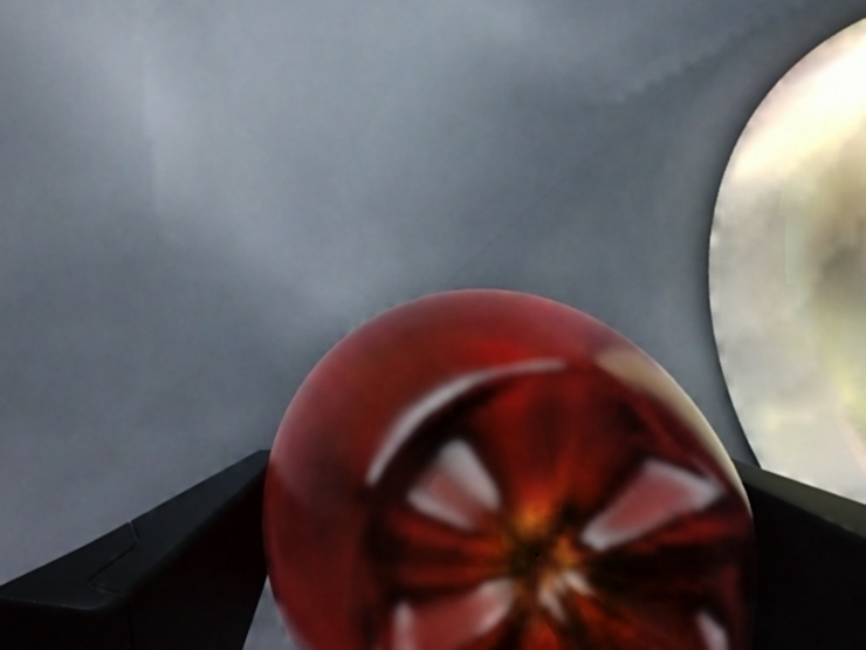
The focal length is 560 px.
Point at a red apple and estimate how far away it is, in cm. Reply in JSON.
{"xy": [544, 466], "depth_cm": 5.8}
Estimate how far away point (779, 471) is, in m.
0.135
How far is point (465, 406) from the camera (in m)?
0.064
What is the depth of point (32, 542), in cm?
13.6
